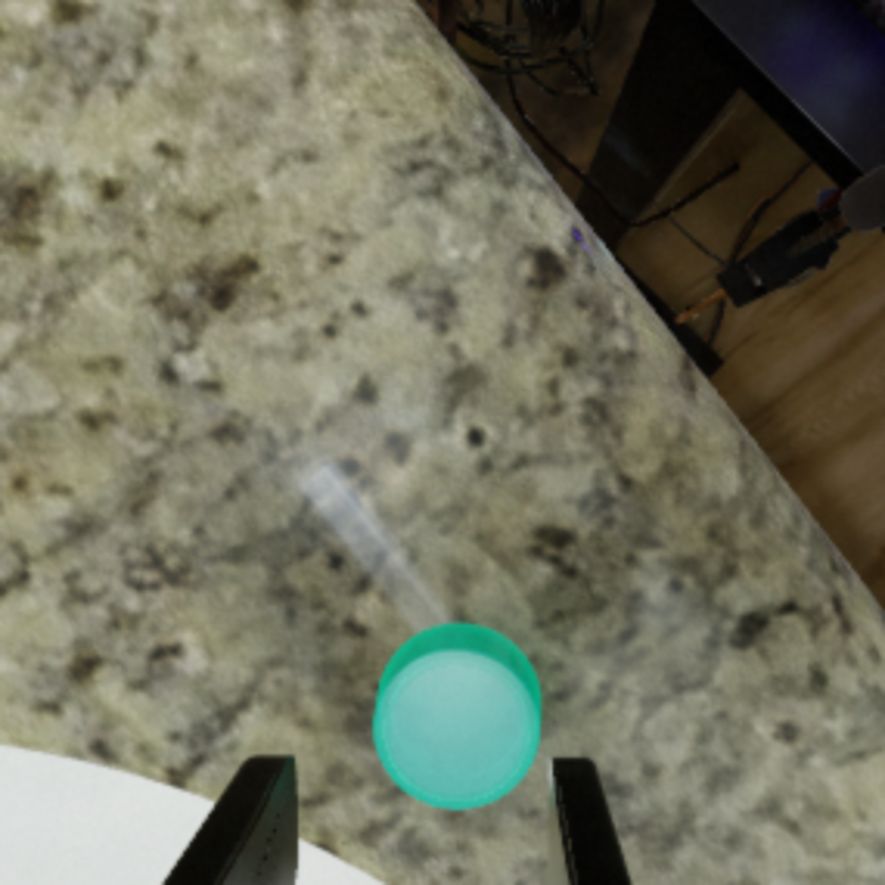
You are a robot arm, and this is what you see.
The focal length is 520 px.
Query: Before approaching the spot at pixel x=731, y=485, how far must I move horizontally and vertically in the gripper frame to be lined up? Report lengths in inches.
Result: 2.2 right, then 1.9 up
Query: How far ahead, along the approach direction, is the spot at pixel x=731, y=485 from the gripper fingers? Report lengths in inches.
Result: 0.8
